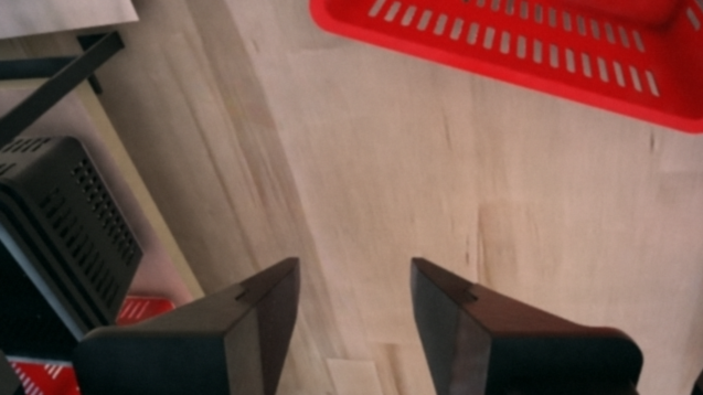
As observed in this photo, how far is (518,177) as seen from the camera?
31.2 centimetres

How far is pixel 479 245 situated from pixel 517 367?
0.250 metres

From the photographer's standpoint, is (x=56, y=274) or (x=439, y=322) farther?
(x=56, y=274)

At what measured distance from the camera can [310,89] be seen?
30.5 cm

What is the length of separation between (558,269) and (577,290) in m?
0.022

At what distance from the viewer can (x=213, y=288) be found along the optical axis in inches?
17.34

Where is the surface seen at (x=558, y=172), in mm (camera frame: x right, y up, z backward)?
(112, 13, -304)

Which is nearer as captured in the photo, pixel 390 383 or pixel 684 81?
pixel 684 81

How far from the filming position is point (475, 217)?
337mm

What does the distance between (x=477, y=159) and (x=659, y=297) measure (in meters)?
0.149

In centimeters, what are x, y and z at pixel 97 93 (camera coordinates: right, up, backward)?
(-13.4, 5.5, -29.8)

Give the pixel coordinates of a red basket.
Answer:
(652, 18)

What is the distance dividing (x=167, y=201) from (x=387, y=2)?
231 millimetres

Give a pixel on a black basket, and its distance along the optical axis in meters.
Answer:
(9, 237), 0.243 meters

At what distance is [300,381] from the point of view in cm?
50.0

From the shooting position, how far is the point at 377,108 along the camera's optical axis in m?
0.304

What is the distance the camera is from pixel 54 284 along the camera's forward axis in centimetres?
26.7

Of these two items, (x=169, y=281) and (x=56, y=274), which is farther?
(x=169, y=281)

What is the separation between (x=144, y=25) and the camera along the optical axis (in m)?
0.303
